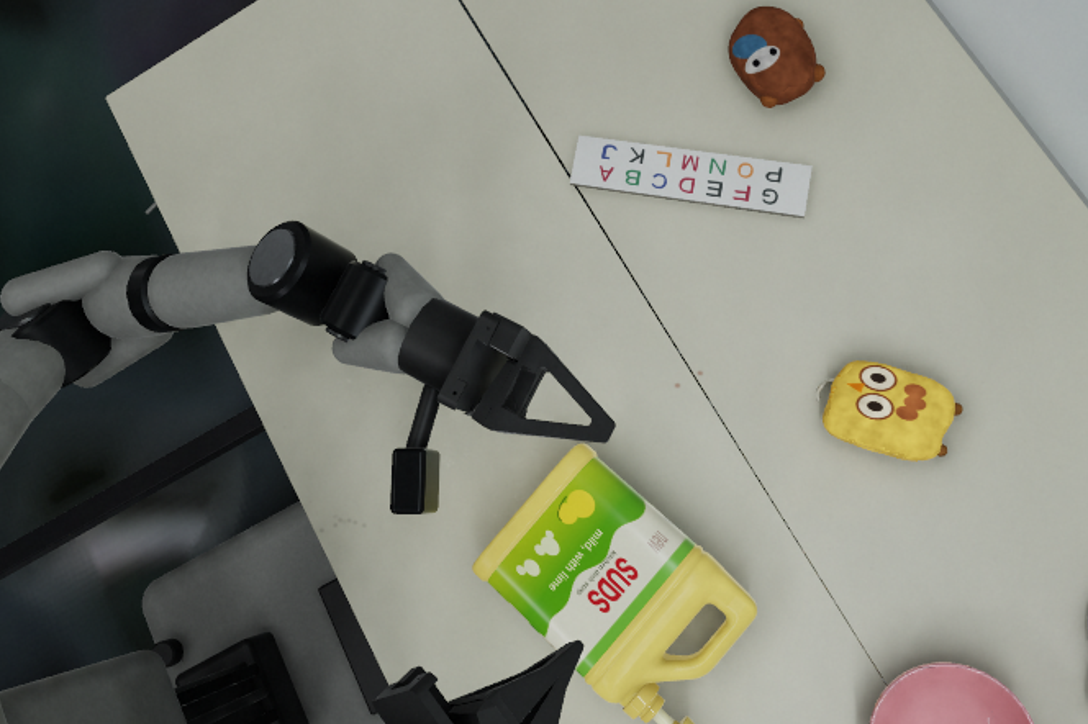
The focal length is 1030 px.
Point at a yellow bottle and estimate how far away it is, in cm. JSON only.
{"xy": [566, 561], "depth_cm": 89.6}
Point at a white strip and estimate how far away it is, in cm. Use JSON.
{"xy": [790, 187], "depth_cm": 100.0}
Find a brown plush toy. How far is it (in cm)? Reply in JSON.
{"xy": [788, 67], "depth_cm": 98.0}
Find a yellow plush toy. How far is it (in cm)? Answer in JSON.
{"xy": [874, 418], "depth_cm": 90.7}
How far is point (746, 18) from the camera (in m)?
1.004
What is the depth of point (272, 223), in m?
1.091
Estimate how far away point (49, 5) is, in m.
2.100
